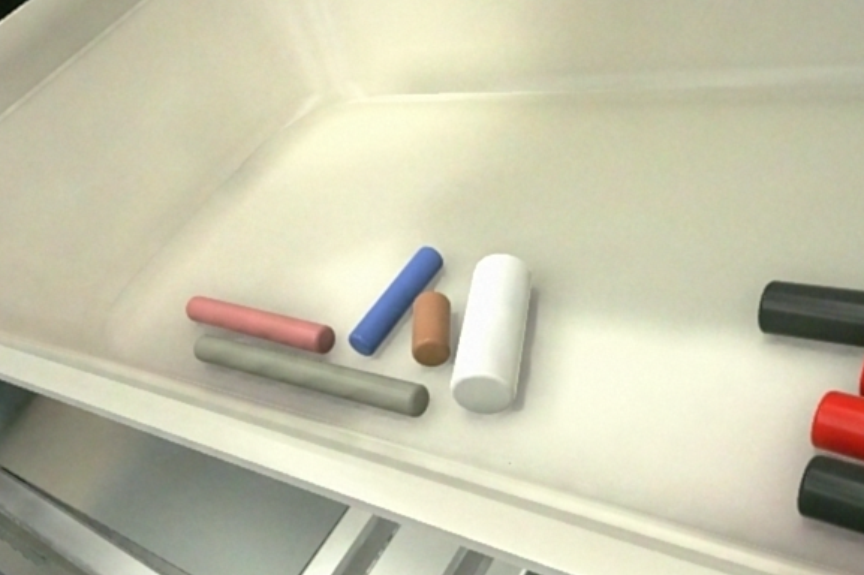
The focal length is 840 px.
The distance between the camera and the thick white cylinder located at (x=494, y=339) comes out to twenty-three centimetres.
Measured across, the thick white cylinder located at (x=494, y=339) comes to two centimetres.
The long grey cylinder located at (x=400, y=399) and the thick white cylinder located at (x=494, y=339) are three centimetres apart.
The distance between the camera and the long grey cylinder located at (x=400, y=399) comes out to twenty-four centimetres.
